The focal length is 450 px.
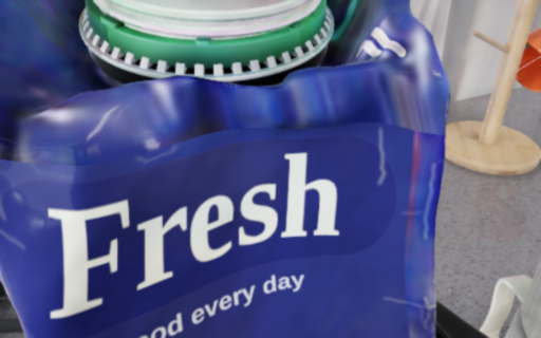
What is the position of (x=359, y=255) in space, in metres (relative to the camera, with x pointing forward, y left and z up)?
(0.063, -0.012, -0.012)

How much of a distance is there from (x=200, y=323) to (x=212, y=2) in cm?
3.9

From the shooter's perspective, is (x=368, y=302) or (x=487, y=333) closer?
(x=368, y=302)

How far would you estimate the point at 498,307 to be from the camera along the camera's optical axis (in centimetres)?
31.4

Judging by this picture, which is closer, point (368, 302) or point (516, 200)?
point (368, 302)

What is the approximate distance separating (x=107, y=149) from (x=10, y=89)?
0.040ft

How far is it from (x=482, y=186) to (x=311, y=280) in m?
0.537

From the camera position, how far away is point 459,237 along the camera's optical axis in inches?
18.23

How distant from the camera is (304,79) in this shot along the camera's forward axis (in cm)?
4.9

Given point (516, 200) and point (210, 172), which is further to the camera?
point (516, 200)

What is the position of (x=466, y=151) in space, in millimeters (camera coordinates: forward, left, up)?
(586, -253, 23)

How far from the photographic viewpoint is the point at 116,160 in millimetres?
47

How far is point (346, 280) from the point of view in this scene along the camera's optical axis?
0.214 ft

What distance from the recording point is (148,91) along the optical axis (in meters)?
0.048

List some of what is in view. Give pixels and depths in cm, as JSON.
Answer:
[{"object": "wooden cup tree", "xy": [470, 142], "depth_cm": 60.8}]

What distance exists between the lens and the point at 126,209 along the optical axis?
48 millimetres

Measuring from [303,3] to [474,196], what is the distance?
20.78 inches

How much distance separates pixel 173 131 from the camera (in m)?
0.050
